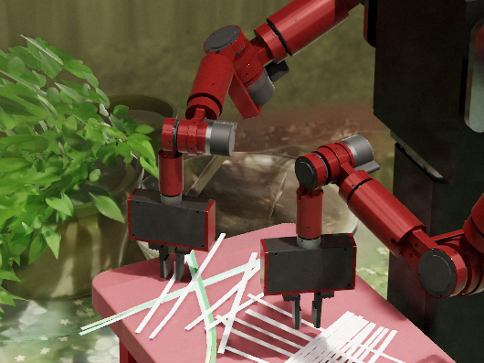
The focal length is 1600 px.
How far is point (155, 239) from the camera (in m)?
2.845
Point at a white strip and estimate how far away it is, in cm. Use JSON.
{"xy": [236, 300], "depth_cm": 282.2}
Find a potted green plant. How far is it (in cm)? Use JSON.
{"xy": [52, 243], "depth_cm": 340.5}
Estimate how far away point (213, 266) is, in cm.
293.9
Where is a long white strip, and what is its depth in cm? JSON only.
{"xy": [162, 325], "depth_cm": 276.6}
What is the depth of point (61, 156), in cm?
344.9
